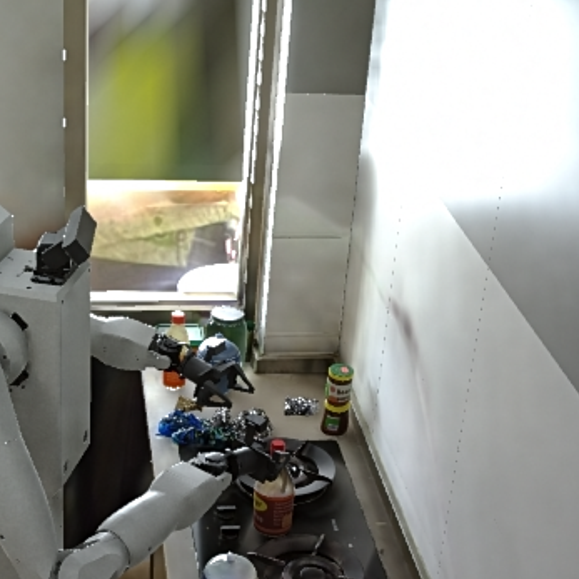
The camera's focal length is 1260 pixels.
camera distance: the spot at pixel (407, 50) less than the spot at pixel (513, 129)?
no
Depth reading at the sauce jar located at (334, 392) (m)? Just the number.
3.20
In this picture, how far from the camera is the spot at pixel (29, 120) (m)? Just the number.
3.25
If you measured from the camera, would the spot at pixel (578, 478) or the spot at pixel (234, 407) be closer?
spot at pixel (578, 478)
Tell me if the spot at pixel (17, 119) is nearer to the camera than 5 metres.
yes
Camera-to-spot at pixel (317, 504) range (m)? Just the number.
2.96
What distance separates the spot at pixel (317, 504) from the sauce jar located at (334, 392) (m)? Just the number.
0.34
